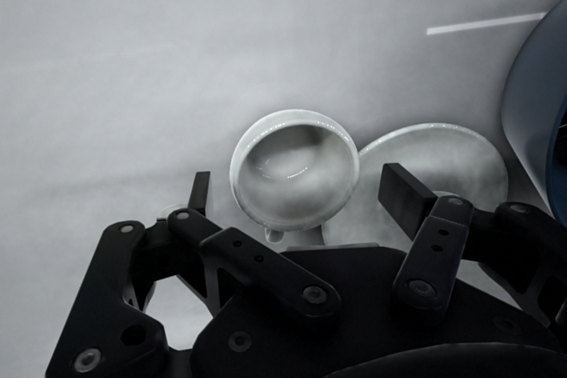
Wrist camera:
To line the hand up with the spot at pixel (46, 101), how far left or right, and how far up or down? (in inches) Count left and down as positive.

(+5, -1)

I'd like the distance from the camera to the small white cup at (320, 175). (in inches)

7

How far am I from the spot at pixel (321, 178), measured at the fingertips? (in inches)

1

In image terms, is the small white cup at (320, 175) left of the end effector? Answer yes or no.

No

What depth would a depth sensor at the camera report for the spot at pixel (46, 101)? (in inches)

7

